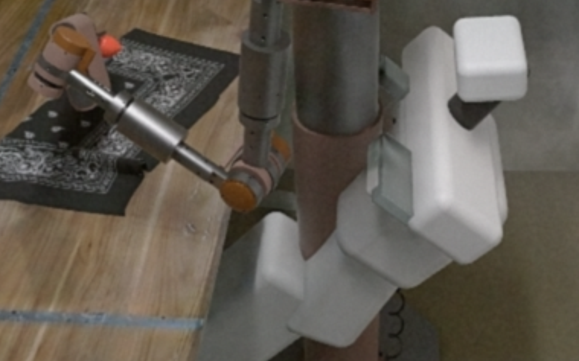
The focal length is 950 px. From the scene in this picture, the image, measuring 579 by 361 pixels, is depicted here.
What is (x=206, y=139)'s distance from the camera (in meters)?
1.67

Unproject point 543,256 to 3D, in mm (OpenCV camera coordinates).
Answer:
(705, 212, 2608)

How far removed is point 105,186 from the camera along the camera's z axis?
5.204 feet

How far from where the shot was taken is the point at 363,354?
2.19 metres

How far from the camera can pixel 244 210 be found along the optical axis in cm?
141.7

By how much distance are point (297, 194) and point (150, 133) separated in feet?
1.94

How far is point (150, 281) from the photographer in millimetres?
1425

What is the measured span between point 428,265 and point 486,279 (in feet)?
2.75

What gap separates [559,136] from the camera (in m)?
2.79

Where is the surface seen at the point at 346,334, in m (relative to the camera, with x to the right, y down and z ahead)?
(0.123, 0.329, 2.041)

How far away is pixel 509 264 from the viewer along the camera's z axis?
8.507 feet

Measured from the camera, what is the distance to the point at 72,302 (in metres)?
1.40

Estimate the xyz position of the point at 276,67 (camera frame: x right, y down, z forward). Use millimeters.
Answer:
(-17, -151, 1271)

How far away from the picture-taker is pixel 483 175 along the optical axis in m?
1.64

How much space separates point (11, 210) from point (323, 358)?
902mm

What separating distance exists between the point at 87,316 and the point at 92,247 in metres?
0.14
